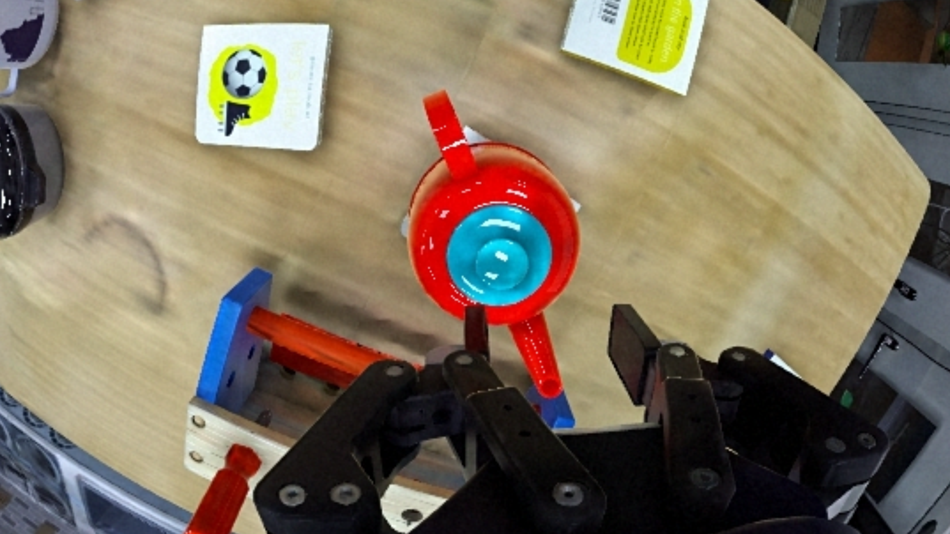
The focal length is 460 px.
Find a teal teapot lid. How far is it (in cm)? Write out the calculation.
Location: (499, 241)
Edge pixels: (447, 255), (551, 255)
Apparent size = 551 − 447 = 104 px
Actual size ≈ 5.5 cm
Depth = focal length × actual size / apparent size = 460 × 5.5 / 104 = 24.3 cm
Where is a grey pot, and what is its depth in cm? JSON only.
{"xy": [46, 168], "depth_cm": 28.7}
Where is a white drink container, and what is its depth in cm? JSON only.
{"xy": [18, 22], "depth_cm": 22.1}
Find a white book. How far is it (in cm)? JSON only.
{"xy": [246, 85], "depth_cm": 29.3}
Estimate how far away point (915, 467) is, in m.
0.47
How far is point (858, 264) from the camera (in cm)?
35.9
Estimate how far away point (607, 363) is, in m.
0.38
